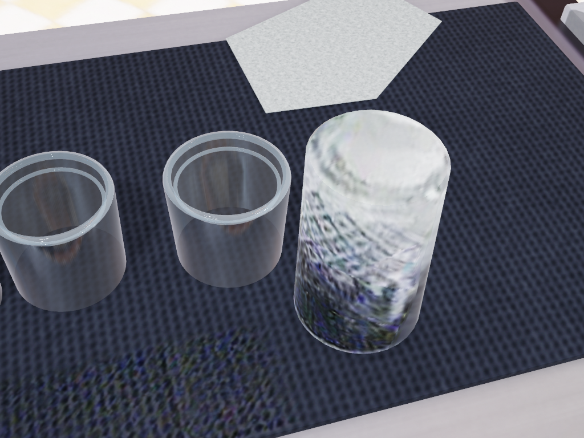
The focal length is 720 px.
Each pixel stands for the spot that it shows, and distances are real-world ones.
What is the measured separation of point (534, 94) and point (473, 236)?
203mm

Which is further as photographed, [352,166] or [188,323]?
[188,323]

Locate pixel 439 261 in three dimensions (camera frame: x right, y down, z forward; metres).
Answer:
(0.113, 0.032, 0.550)

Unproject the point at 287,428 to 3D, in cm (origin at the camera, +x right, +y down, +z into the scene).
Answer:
(-0.3, 13.2, 45.5)

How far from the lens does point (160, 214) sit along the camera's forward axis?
57.0 centimetres

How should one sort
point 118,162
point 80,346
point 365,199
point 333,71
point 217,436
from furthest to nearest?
point 333,71
point 118,162
point 80,346
point 217,436
point 365,199

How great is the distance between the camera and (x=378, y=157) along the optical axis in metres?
0.413

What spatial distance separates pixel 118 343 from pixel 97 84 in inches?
11.26

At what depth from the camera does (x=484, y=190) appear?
1.979 feet

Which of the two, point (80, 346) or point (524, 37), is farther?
point (524, 37)

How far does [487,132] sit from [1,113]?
435mm

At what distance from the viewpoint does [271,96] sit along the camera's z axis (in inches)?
26.39

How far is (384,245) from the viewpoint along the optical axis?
1.345 ft

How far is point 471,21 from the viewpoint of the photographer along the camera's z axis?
772 millimetres

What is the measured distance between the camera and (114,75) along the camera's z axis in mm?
684

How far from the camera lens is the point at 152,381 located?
0.472 metres

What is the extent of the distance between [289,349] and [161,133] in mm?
244
